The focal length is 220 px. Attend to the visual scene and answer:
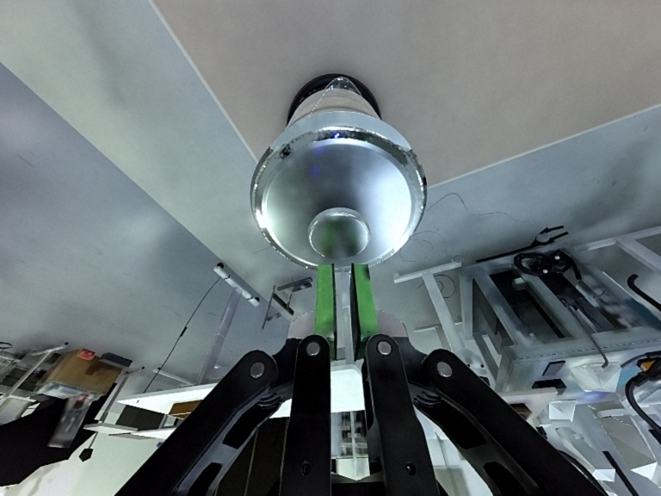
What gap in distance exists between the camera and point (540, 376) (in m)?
1.176

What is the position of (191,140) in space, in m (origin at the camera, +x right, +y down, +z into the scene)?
(-0.696, -0.536, 1.093)

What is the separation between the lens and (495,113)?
0.759 ft

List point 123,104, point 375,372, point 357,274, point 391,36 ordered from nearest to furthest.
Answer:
point 375,372 < point 357,274 < point 391,36 < point 123,104

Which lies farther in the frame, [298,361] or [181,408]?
[181,408]

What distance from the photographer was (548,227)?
146.2 centimetres

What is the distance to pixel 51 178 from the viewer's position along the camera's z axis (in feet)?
4.030

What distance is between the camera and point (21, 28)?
0.825 meters

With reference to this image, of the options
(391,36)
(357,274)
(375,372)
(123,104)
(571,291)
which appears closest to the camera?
(375,372)

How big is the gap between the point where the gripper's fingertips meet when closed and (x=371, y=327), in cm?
3.7

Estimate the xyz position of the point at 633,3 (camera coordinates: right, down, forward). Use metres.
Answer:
(0.248, -0.200, 0.178)

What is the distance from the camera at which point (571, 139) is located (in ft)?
3.575

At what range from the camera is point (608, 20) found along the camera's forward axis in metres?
0.185

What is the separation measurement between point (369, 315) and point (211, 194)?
144.6cm

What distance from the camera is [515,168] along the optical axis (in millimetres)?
1188

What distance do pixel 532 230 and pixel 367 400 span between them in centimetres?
194.8

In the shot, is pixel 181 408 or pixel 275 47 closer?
pixel 275 47

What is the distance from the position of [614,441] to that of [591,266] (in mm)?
810

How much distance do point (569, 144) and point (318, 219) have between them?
1.653 meters

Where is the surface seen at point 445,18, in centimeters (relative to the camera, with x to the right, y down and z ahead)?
(9.7, -19.4, 18.4)

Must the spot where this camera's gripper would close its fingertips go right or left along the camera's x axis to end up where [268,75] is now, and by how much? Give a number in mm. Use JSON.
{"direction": "left", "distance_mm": 67}

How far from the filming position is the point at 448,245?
157.3 centimetres

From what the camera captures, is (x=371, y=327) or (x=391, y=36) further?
(x=391, y=36)

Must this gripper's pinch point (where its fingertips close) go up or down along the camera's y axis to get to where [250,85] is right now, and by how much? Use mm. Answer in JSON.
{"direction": "up", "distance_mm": 176}

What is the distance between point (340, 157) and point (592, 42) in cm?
28.5

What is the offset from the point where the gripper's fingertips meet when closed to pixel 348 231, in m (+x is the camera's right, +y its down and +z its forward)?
(0.002, -0.024, -0.012)

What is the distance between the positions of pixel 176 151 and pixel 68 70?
438 mm
